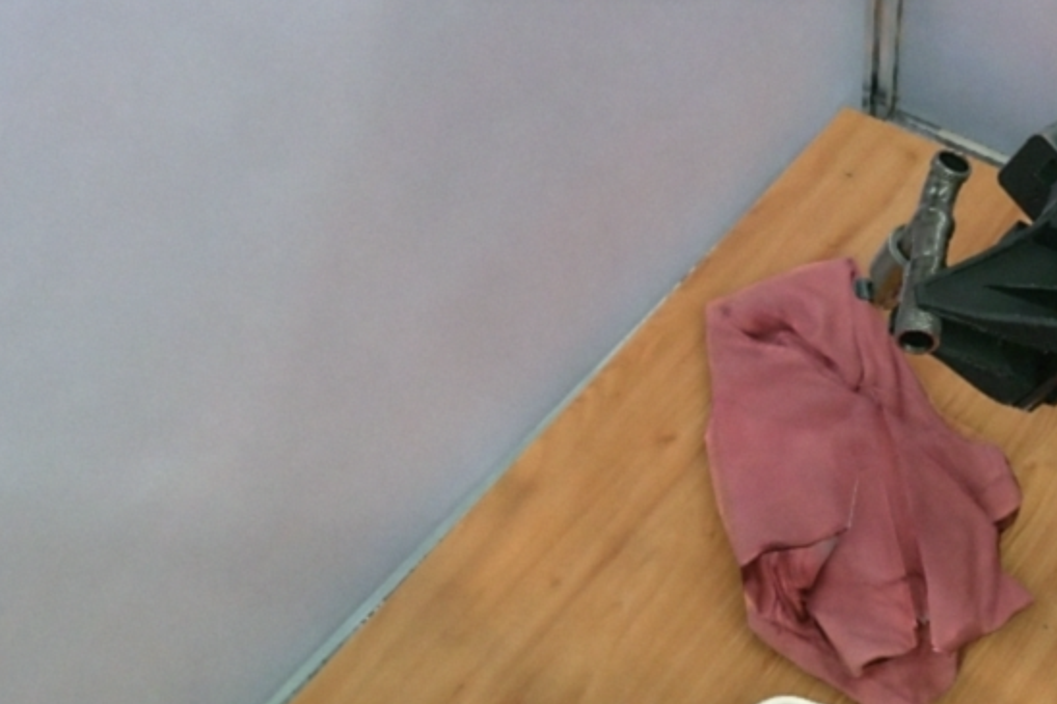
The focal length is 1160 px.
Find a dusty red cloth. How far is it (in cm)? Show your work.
Location: (830, 440)
Edge pixels: (725, 531), (1006, 455)
Size in pixels = √((1006 − 725)² + (531 − 455)²) = 291 px
Actual size ≈ 21.8 cm
Distance from the camera = focal length × actual size / size in pixels = 1160 × 21.8 / 291 = 86.9 cm
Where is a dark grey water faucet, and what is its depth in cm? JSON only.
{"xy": [948, 172], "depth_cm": 54.8}
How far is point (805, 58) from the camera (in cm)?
103.9
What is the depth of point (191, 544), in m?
0.739
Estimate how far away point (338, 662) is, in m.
0.874
